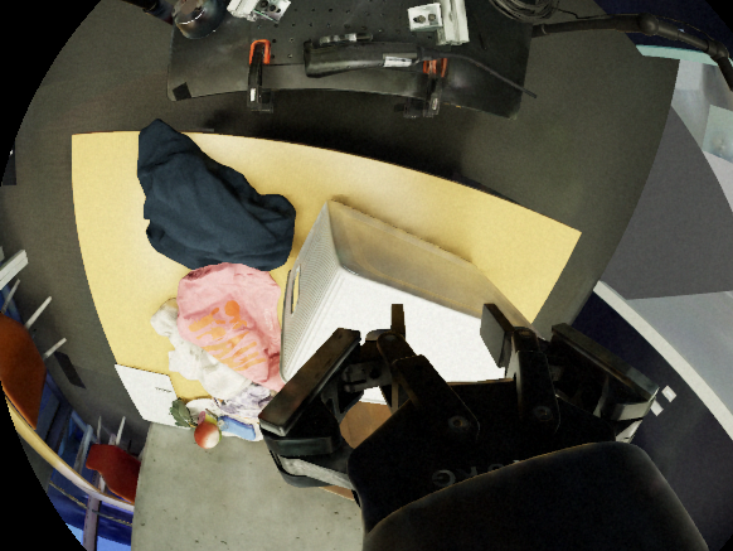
| the navy blue shirt near (188, 189) lateral offset relative to the gripper | 33.8cm left |
| the spot at pixel (346, 49) left/right of gripper | Left |
| gripper advance to level with the navy blue shirt near (188, 189) | 21.1cm |
| the spot at pixel (414, 95) vert. offset from the tool axis, wrist cam | 22.9cm up |
| the spot at pixel (423, 11) ahead of fingertips along the approach axis | 25.2cm |
